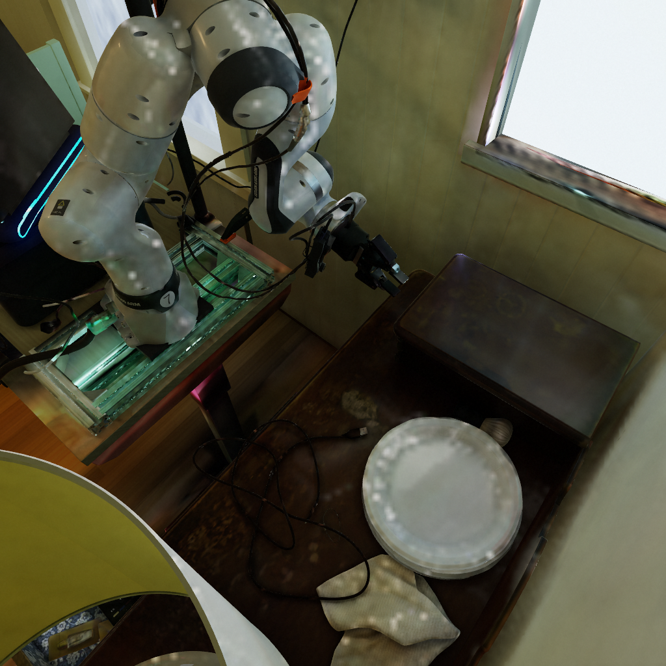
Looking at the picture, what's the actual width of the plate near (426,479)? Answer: 25.6 cm
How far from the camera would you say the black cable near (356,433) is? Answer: 91.4 cm
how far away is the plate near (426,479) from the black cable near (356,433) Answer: 14.7 cm
